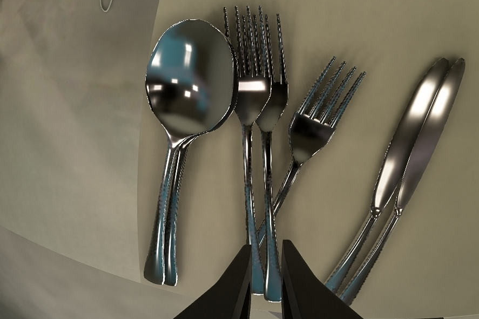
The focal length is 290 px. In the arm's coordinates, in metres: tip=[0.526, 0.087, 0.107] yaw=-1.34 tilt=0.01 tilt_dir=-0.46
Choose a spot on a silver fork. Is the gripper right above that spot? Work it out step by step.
Silver fork: pixel (264, 121)
Where the gripper would land: (268, 187)
Gap right in the image ~ -0.003 m
Gap up in the image ~ 0.036 m
Image right, in the arm's axes = (cos(yaw), sin(yaw)) = (cos(-1.34), sin(-1.34)) = (0.229, -0.973)
Image up, in the arm's axes = (-sin(yaw), cos(yaw)) = (0.973, 0.229)
Move = gap right * image right + gap up * image up = -0.003 * (0.229, -0.973) + 0.036 * (0.973, 0.229) = (0.034, 0.011) m
Target = tip + move = (0.526, 0.087) + (0.034, 0.011) = (0.560, 0.098) m
Distance to move = sqrt(0.034**2 + 0.011**2) = 0.036 m
Lined up (within 0.02 m)? 0.036 >= 0.02, so no
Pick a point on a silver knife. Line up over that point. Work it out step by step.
Silver knife: pixel (423, 155)
Where the gripper would land: (268, 187)
Gap right in the image ~ 0.097 m
Gap up in the image ~ 0.018 m
Image right, in the arm's axes = (cos(yaw), sin(yaw)) = (cos(-1.34), sin(-1.34)) = (0.229, -0.973)
Image up, in the arm's axes = (-sin(yaw), cos(yaw)) = (0.973, 0.229)
Move = gap right * image right + gap up * image up = 0.097 * (0.229, -0.973) + 0.018 * (0.973, 0.229) = (0.040, -0.090) m
Target = tip + move = (0.526, 0.087) + (0.040, -0.090) = (0.566, -0.003) m
Distance to move = sqrt(0.040**2 + (-0.090)**2) = 0.098 m
Already lined up (within 0.02 m)? 0.098 >= 0.02, so no
